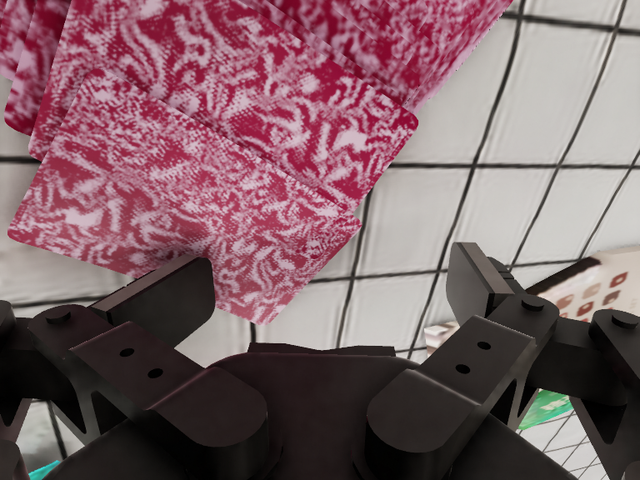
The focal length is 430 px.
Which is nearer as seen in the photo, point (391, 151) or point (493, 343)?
point (493, 343)

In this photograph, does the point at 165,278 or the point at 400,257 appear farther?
the point at 400,257

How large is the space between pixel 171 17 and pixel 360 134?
0.186ft

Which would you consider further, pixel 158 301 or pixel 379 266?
pixel 379 266

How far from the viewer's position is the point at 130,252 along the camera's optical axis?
133 mm

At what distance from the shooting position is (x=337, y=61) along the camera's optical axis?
0.11 meters

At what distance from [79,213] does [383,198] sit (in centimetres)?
9.5

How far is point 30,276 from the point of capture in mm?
130

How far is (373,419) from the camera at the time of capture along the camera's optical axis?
0.06 m

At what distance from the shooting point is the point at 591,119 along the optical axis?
6.16 inches

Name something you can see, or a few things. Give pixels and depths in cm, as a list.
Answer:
- pink patterned rectangle (147, 205): 12.3 cm

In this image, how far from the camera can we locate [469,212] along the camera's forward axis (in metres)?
0.17

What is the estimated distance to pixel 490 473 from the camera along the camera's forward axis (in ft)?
0.21

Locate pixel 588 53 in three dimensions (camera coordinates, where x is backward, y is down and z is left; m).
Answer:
(-0.141, -0.061, -0.088)

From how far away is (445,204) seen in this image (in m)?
0.16

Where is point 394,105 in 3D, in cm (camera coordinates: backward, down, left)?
(-12.1, -3.8, -2.1)

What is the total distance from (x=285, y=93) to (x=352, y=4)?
0.03 metres

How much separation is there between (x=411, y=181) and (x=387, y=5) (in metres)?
0.06
